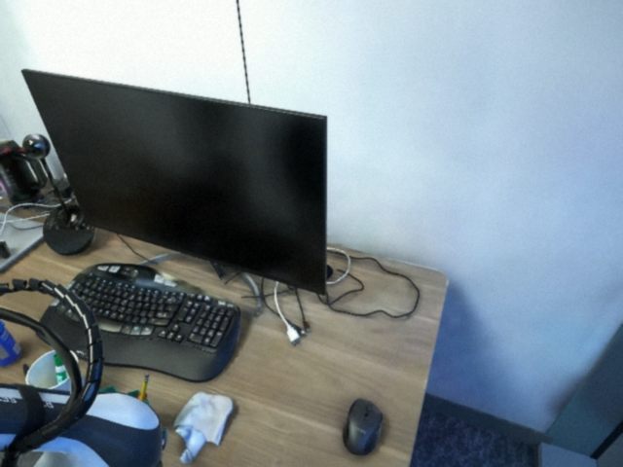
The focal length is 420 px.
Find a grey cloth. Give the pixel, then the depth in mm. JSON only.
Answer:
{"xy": [205, 427], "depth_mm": 812}

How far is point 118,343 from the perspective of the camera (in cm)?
94.4

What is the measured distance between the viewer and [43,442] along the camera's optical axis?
34.3 cm

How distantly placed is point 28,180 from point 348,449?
51.01 inches

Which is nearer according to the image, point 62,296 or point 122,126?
point 62,296

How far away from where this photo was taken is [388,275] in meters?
1.129

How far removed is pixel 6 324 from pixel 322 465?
830 millimetres

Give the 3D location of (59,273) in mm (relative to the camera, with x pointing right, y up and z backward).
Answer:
(-689, -111, -1163)

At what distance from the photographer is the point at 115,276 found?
3.538ft

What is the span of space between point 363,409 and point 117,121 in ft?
2.517

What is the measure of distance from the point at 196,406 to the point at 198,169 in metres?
0.478

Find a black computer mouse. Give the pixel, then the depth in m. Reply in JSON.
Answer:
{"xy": [358, 433], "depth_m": 0.772}

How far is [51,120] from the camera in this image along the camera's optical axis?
0.977m

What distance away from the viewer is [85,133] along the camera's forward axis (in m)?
0.956

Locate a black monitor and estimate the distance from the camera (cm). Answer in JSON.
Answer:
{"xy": [120, 158], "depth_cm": 95.7}

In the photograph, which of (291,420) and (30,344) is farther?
(30,344)

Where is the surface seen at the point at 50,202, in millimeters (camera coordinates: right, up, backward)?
(-880, 103, -1429)

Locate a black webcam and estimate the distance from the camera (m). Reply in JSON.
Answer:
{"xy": [63, 232], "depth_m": 1.213}

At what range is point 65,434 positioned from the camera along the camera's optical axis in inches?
14.70

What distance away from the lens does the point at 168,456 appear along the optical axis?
78.2cm

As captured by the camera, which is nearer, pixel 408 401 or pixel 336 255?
pixel 408 401
